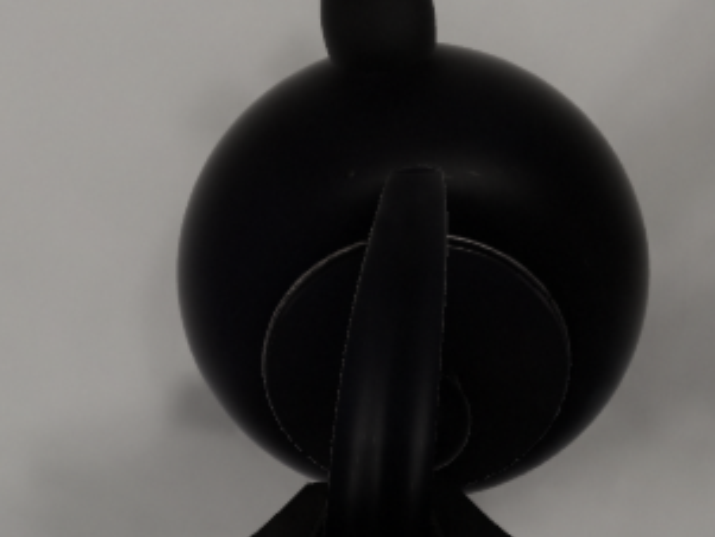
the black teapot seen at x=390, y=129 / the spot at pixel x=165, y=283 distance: 16.2 cm
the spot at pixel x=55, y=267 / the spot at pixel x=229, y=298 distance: 14.5 cm
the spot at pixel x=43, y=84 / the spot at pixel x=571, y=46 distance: 19.3 cm
